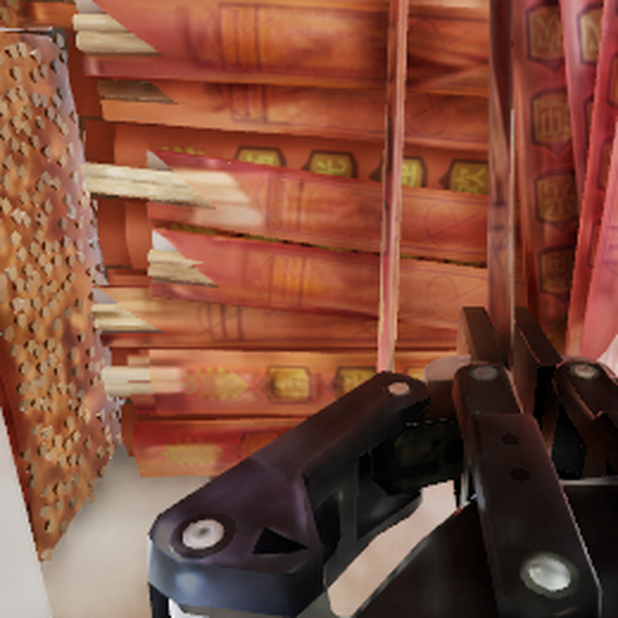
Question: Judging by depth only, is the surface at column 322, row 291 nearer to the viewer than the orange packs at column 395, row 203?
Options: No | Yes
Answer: No

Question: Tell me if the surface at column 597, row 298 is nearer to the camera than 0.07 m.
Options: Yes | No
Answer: No

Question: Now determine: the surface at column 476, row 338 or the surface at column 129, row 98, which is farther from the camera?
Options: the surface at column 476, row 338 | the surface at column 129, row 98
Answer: the surface at column 129, row 98

